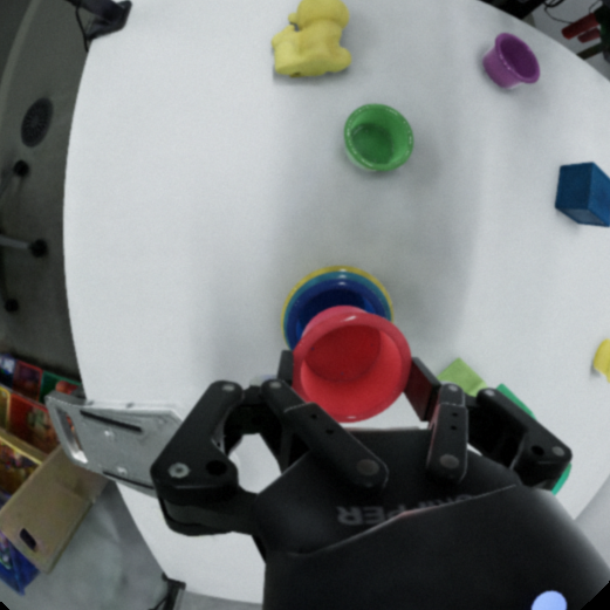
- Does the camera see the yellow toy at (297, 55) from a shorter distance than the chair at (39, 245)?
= yep
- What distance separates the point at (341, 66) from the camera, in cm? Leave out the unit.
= 19.2
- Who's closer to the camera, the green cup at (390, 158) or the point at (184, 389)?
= green cup at (390, 158)
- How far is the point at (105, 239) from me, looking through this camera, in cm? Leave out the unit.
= 24.4
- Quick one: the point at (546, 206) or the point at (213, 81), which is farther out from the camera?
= point at (546, 206)
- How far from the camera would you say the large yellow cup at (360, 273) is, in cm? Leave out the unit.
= 21.1
